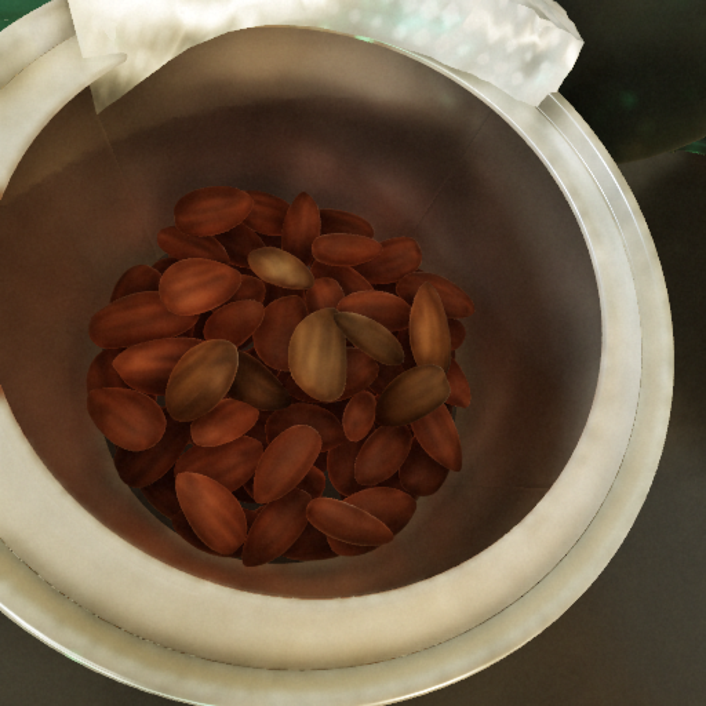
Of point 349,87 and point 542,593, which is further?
point 349,87

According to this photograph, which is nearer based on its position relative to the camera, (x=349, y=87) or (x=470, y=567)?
(x=470, y=567)

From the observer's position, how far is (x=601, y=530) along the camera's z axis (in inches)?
1.89

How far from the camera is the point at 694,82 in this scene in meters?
0.092

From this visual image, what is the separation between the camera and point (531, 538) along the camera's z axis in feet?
0.155

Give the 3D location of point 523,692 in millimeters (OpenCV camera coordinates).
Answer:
(38, 76, 100)

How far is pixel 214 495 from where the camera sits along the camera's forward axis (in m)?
0.076

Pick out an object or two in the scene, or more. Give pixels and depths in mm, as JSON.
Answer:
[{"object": "almond", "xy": [204, 524], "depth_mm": 74}]

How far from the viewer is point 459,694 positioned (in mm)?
97

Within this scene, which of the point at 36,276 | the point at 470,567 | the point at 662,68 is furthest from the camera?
the point at 662,68

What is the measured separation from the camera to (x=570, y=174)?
63mm

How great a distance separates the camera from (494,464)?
0.269ft

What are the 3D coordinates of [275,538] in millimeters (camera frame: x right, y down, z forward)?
(-14, 32, 79)

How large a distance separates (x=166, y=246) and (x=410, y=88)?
0.054m

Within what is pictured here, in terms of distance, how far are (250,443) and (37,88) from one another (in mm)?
59

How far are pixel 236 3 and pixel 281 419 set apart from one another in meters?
0.063

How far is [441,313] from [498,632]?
5.8cm

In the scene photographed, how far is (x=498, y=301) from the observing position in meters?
0.093
